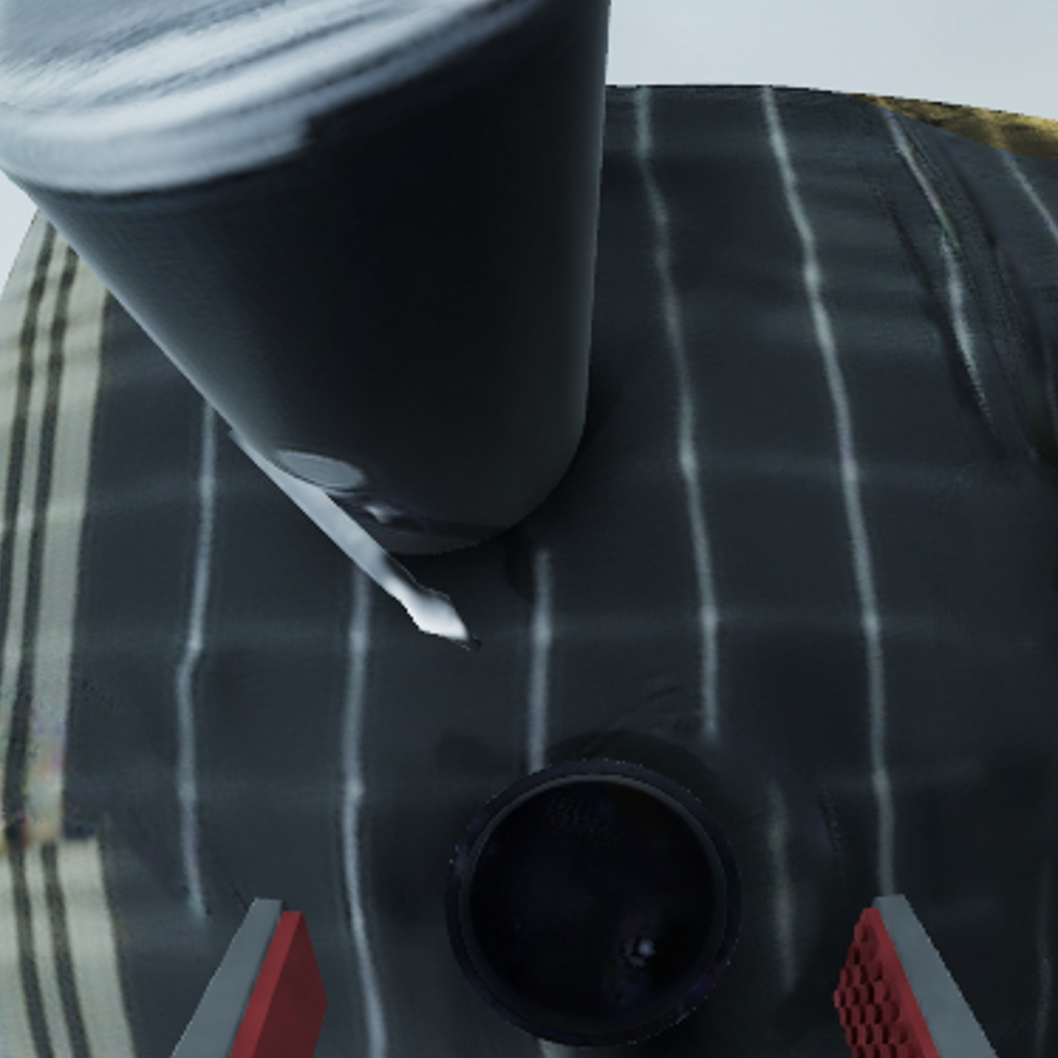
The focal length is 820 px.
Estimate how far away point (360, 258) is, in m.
0.076
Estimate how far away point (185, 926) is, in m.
0.171
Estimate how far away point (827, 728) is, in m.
0.180
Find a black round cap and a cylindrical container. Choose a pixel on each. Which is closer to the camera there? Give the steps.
Black round cap: pixel (584, 929), depth ~ 16.8 cm
Cylindrical container: pixel (369, 80), depth ~ 5.5 cm
Depths: 5.5 < 16.8
Answer: cylindrical container
